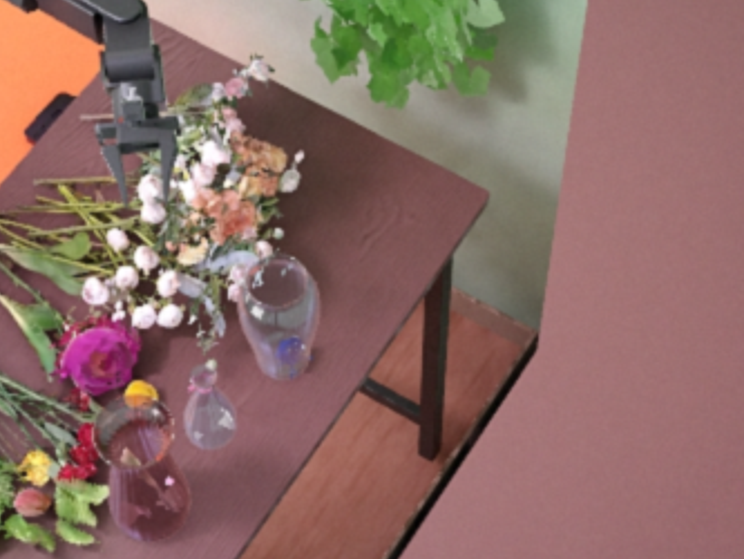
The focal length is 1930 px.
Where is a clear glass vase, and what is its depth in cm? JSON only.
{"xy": [287, 285], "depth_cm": 251.9}
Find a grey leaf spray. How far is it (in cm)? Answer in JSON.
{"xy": [195, 291], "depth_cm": 255.5}
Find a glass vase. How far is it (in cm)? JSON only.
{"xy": [139, 499], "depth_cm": 235.8}
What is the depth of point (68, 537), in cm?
244.4
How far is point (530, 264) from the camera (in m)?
3.257
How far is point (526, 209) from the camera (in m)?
3.132
